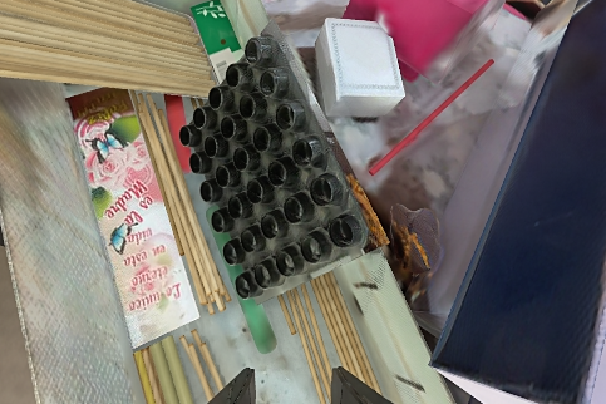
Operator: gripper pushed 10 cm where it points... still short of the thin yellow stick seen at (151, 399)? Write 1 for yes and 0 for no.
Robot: 0
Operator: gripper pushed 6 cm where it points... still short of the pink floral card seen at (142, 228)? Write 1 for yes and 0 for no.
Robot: 1
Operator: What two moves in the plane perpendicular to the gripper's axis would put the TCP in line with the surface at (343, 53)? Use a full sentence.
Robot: Aligning the claw with the surface at (343, 53) in the gripper's frame takes 1.4 in right and 2.6 in up.
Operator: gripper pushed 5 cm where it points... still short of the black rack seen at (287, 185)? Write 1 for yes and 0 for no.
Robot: 1
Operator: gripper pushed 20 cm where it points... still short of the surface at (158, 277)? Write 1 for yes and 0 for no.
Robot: 0
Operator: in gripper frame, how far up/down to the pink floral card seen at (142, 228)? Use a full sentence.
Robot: The gripper's vertical error to the pink floral card seen at (142, 228), expressed in its own frame, is 1.8 in down.
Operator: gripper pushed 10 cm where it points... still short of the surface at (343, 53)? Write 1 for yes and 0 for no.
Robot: 1
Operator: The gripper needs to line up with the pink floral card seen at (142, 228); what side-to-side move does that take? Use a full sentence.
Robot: The left/right displacement of the pink floral card seen at (142, 228) relative to the tool tip is 3.9 in left.
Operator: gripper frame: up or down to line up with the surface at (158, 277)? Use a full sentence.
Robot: In the gripper's own frame, pointing straight at the surface at (158, 277) requires the gripper to move down.
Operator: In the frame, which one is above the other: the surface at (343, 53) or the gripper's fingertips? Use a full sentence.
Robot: The surface at (343, 53) appears above the gripper's fingertips in the frame.
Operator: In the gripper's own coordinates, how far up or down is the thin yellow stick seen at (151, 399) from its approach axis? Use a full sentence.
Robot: The up/down move of the end effector in its own frame that lines it up with the thin yellow stick seen at (151, 399) is 4.6 in down.
